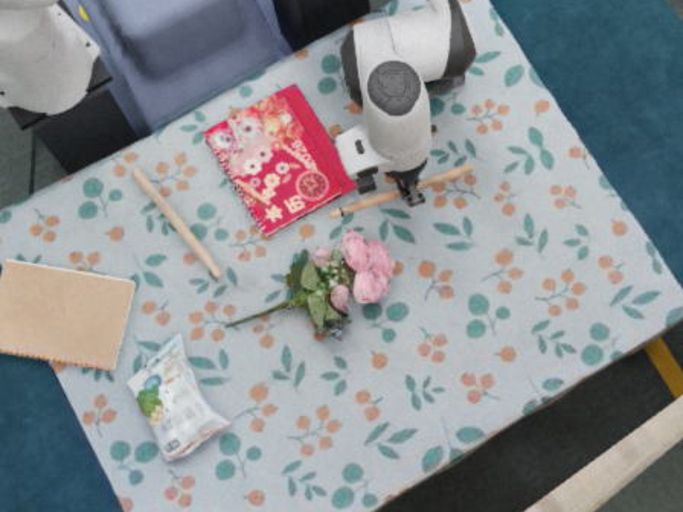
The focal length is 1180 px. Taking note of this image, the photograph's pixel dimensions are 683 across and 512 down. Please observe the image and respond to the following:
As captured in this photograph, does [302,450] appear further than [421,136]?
Yes

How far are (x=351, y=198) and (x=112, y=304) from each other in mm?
410

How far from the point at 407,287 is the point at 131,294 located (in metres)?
0.432

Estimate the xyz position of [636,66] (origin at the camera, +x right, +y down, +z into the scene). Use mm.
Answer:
(491, -317, 1950)

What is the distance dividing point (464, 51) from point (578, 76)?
1.486 ft

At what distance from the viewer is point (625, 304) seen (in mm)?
1824

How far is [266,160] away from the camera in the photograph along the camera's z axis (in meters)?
1.935

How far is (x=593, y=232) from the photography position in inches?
73.41

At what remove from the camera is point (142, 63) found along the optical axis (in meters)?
2.139

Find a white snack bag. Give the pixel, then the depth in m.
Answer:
(173, 424), 1.792 m

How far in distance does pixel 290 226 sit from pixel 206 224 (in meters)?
0.134

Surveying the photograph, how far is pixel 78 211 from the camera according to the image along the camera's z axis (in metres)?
1.947

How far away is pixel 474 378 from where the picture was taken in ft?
5.927

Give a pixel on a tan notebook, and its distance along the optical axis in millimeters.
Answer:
(73, 304), 1886 millimeters

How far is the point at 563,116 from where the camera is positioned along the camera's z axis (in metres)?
1.931

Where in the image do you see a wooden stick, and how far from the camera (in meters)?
[191, 243], 1.896 meters

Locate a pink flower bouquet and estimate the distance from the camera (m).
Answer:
[328,287], 1.848 m

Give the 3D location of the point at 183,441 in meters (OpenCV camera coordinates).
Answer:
(-0.235, 0.277, 1.793)

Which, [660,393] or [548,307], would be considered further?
[660,393]

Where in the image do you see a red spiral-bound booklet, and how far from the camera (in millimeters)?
(307, 165), 1927 millimeters

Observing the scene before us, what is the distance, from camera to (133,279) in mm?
1903

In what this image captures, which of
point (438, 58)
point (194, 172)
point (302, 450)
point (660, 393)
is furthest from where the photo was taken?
point (660, 393)
